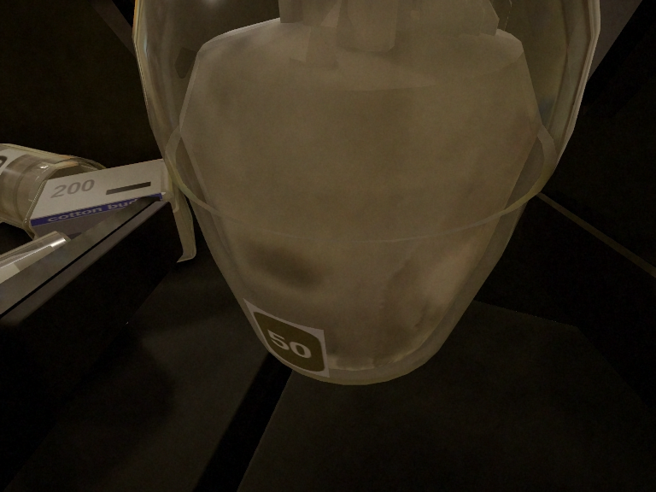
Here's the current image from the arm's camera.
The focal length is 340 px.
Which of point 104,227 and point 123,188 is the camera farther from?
Point 123,188

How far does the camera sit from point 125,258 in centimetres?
About 6.2 cm

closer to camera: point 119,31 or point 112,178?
Point 119,31

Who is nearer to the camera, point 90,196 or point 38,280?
Point 38,280

